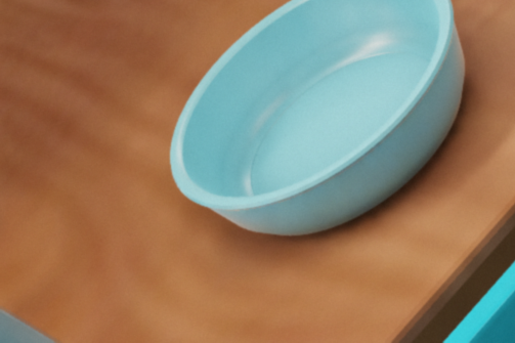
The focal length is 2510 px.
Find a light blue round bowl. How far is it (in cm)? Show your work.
Pixel: (343, 63)
Edge pixels: (198, 203), (453, 12)
Apparent size = √((453 - 198)² + (203 - 12)²) = 319 px
Actual size ≈ 6.9 cm
Distance = focal length × actual size / apparent size = 2510 × 6.9 / 319 = 54.3 cm
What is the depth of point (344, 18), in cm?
57.8
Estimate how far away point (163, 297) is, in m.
0.557
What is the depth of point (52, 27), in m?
0.681
